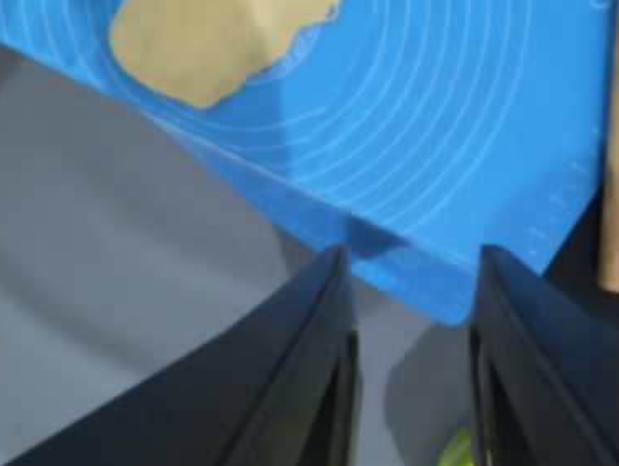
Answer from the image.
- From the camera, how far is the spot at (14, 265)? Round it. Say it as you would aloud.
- sixty-four centimetres
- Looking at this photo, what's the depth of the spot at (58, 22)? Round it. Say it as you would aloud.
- thirty-five centimetres
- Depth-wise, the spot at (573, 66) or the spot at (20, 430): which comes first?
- the spot at (573, 66)
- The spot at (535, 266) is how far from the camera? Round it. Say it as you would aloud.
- thirty-seven centimetres
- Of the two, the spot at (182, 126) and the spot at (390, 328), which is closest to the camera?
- the spot at (182, 126)
